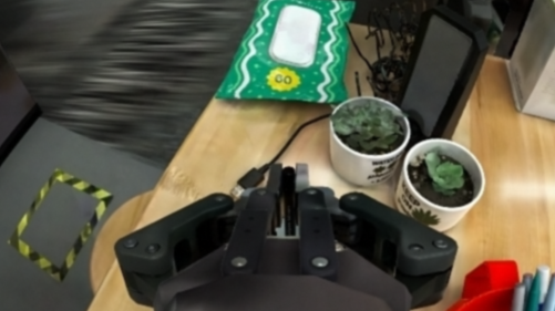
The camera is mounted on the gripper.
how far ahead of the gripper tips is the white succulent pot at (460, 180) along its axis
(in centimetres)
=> 9.2 cm.
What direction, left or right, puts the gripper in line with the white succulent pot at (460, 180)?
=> Right.
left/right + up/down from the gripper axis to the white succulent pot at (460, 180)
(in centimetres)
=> Right: 15.5 cm, down: 4.4 cm.
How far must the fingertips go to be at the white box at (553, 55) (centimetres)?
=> 36.9 cm.
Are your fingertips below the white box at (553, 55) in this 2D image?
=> Yes.
